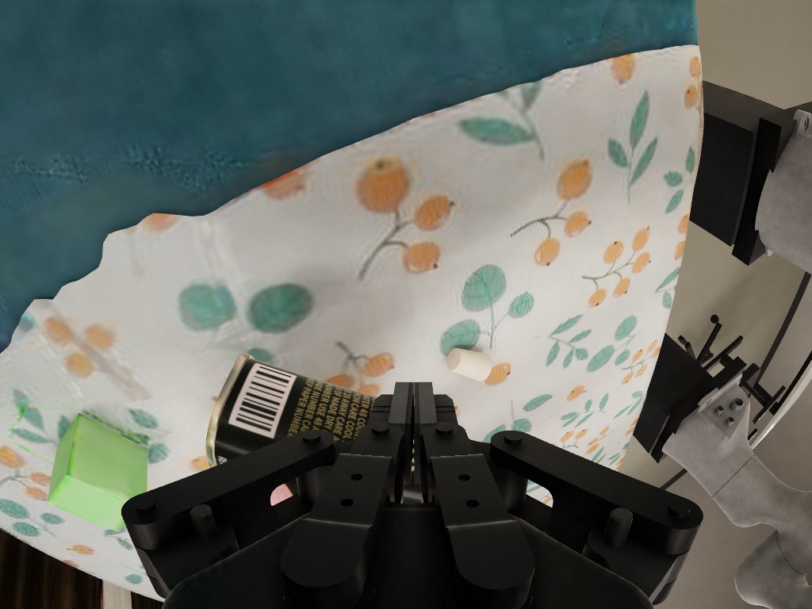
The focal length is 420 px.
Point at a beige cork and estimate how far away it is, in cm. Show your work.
Position in the image: (473, 368)
Endpoints: (448, 354), (490, 370)
Apparent span = sqrt((490 - 448)^2 + (370 - 354)^2) = 45 px
Physical span ≈ 3.1 cm
Depth = focal length * physical span / apparent span = 420 * 3.1 / 45 = 28.9 cm
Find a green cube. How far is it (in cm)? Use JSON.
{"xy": [78, 489], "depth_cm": 17.3}
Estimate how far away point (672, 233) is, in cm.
30.9
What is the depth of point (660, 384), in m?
0.659
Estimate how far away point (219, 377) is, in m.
0.226
